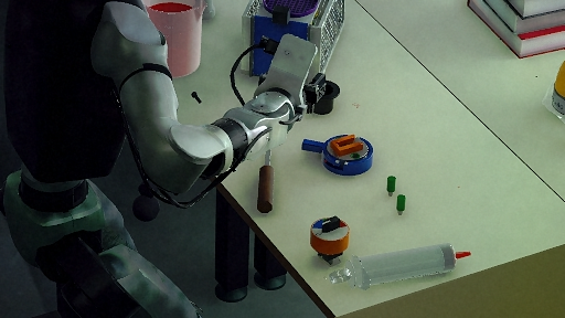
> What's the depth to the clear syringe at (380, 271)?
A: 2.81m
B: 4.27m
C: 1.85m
A
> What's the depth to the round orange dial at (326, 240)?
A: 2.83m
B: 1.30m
A
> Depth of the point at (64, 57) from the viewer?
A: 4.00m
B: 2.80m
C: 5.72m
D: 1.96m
B
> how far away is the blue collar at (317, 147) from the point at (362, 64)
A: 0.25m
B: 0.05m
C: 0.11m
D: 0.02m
A
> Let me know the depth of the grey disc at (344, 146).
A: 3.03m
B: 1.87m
A
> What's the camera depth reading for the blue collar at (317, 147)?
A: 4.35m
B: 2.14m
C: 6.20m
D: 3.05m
D
